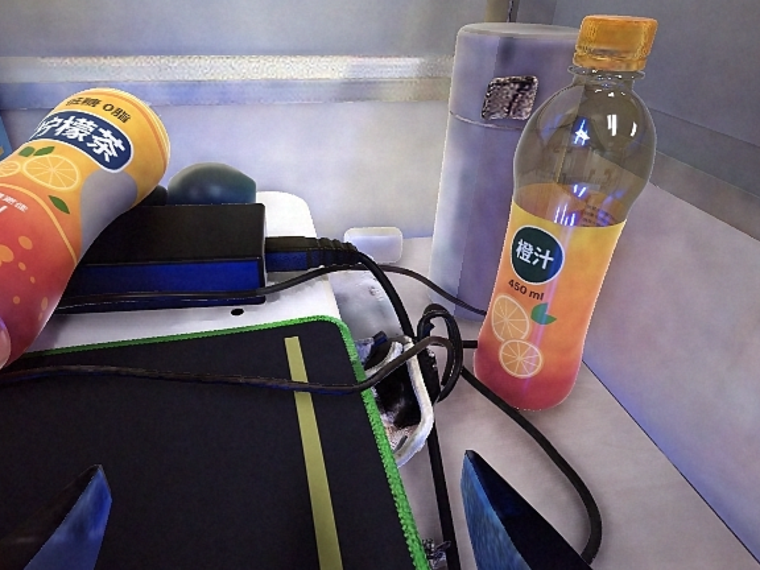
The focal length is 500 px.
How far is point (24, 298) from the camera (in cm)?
18.9
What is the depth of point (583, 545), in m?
0.241
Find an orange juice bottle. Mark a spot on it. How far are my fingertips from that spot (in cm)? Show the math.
Where the fingertips would meet: at (288, 477), depth ≈ 10.5 cm
Orange juice bottle: at (569, 155), depth ≈ 22.7 cm
Forward = object depth - fingertip depth = 22.7 - 10.5 = 12.2 cm
Right of the fingertips ≈ 11.3 cm
Down from the fingertips ≈ -10.0 cm
Distance = sqrt(forward^2 + right^2 + down^2) = sqrt(12.2^2 + 11.3^2 + (-10.0)^2) = 19.4 cm
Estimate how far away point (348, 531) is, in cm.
17.0
